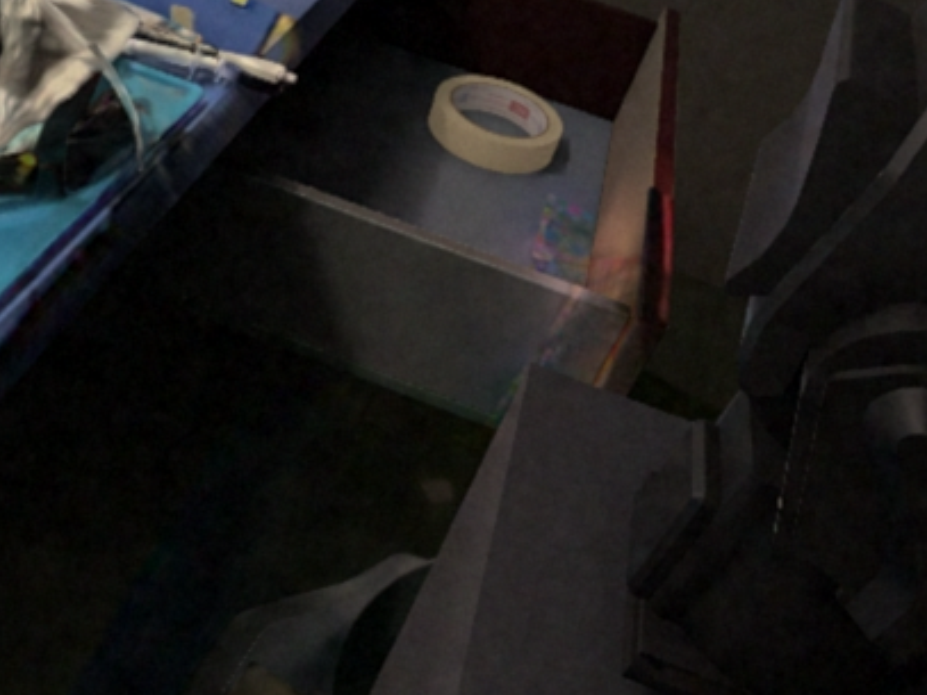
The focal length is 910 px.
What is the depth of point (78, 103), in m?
0.315
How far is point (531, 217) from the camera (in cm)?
65.4
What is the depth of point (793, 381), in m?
0.167
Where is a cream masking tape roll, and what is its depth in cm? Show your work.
Location: (520, 160)
Endpoints: (435, 101), (555, 149)
Size in pixels = √((555 - 435)² + (149 - 101)²) = 129 px
Actual size ≈ 9.9 cm
Distance = focal length × actual size / size in pixels = 910 × 9.9 / 129 = 69.8 cm
